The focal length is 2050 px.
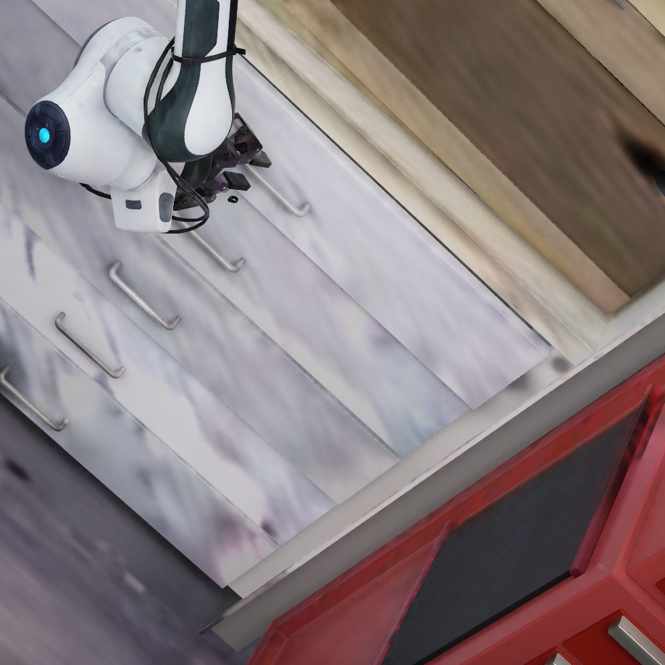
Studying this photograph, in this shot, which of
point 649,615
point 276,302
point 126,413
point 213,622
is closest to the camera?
point 649,615

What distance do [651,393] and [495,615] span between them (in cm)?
31.8

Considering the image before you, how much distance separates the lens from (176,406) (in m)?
2.707

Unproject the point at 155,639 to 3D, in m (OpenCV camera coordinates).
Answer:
(-0.251, 0.436, 2.912)

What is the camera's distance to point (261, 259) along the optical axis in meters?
2.506

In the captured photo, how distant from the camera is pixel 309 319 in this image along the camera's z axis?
8.313 ft

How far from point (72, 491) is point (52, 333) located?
33.3 centimetres

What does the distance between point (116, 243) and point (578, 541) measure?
76.4 cm

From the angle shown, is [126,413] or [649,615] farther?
[126,413]

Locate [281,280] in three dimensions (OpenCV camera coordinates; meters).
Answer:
(-0.062, -0.064, 2.513)

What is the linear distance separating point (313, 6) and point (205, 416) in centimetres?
62.5

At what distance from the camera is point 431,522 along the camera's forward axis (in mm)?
2591

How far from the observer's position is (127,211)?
2214 millimetres

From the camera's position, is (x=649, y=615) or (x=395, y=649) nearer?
(x=649, y=615)

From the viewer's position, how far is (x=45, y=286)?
104.99 inches

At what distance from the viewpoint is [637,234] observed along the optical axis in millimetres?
2387

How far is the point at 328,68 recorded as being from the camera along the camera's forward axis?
236.9 centimetres
